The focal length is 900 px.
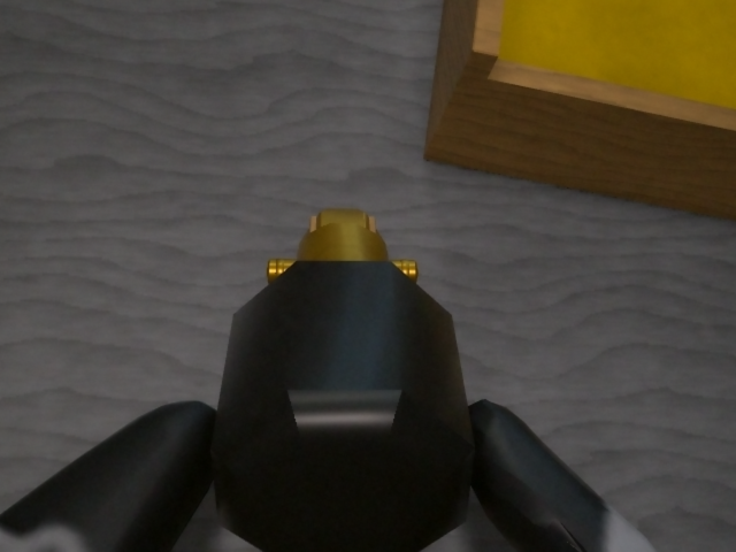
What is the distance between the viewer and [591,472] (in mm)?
189

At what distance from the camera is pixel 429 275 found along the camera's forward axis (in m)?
0.198

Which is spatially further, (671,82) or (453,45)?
(671,82)

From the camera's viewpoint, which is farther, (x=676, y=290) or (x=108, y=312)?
(x=676, y=290)

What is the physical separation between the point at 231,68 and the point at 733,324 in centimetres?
13.0

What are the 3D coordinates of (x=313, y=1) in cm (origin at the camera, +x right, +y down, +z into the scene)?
(-1.3, -6.6, 21.7)

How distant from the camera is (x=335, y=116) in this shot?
0.208 m

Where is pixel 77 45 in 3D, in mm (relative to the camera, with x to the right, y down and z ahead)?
(-66, -52, 204)

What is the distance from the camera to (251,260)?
0.193 m

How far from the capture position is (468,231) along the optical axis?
0.203m

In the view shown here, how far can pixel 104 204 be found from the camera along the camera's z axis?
19.3 cm

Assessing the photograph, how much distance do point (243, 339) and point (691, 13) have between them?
16.5 cm

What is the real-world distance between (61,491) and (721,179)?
15.6cm

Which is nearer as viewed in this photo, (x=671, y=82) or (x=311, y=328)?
(x=311, y=328)

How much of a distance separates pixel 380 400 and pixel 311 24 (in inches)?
5.71

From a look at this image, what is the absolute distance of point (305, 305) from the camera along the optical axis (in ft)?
0.336

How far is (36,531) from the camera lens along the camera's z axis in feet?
0.299
